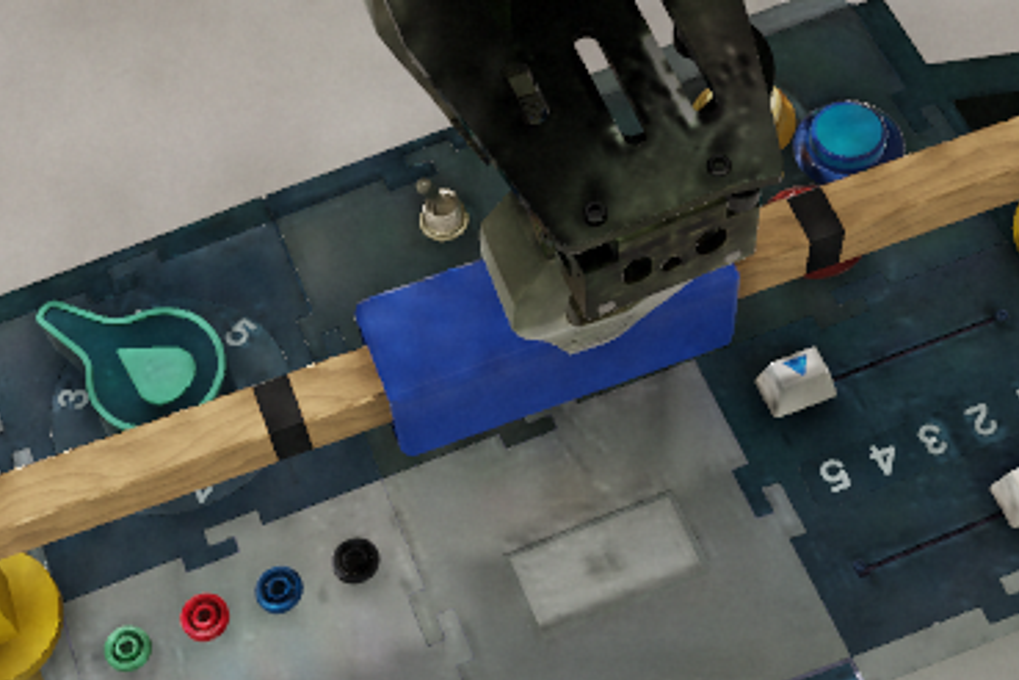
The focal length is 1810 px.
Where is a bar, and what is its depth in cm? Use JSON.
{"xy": [313, 393], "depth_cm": 46.9}
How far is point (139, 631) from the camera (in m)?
0.52
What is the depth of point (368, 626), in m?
0.51
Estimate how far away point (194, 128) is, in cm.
70.6
